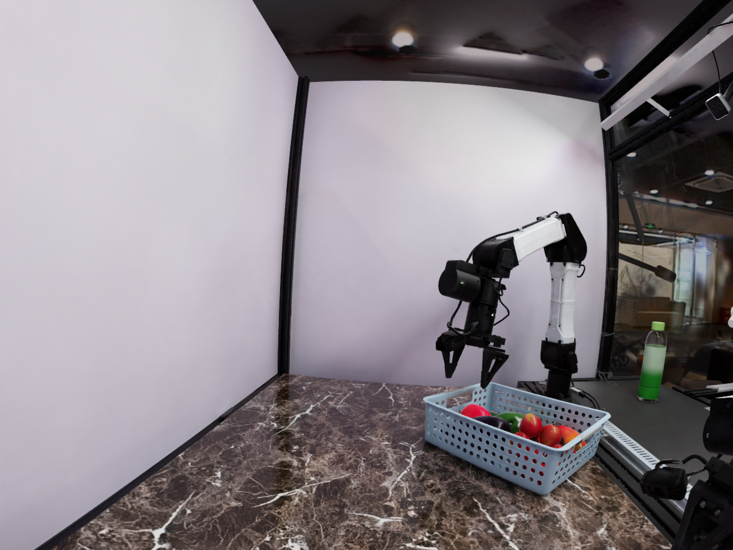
quick check: the green bottle @ x=659, y=348 or point x=369, y=548 closer to cam?
1. the green bottle @ x=659, y=348
2. point x=369, y=548
Answer:
2
How far do you reckon the blue plastic basket @ x=505, y=465 is from point x=369, y=548?
1. 25.7 cm
2. 12.2 cm
Answer:
1
What's the as-the-crow-flies distance from the green bottle @ x=659, y=348 to point x=187, y=519?
1. 65.8 cm
2. 107.4 cm
3. 175.3 cm
Answer:
2
How far off is point x=605, y=121 from whoever took this picture?
1. 122.9 cm
2. 42.5 cm
3. 60.5 cm
4. 86.2 cm
Answer:
4
Report the depth value at the blue plastic basket @ x=505, y=465.
1. 27.3 cm
2. 50.2 cm
3. 92.4 cm
Answer:
2
